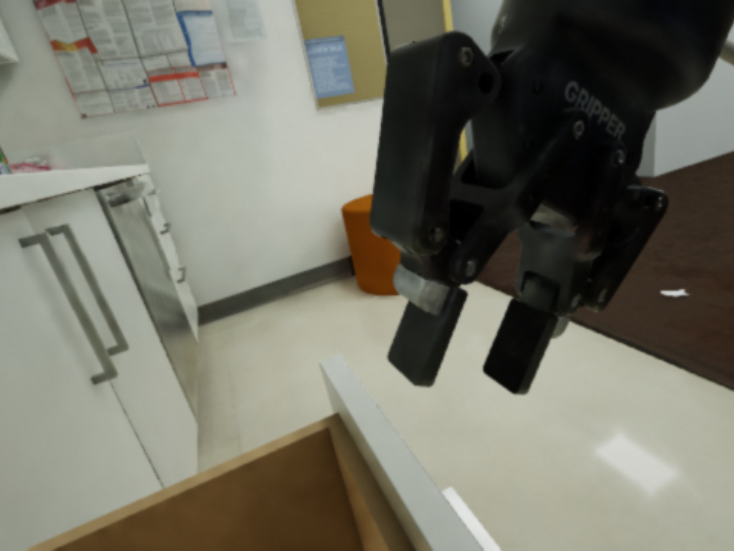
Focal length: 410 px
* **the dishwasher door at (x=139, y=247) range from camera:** 1.255 m
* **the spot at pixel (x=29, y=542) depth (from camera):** 0.393 m
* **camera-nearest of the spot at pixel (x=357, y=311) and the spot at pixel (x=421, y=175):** the spot at pixel (x=421, y=175)
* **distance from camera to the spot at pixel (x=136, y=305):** 1.046 m
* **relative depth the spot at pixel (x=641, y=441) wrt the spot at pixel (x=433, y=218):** 0.853 m
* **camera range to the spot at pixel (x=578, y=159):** 0.142 m
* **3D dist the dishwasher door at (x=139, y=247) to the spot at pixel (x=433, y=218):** 1.334 m
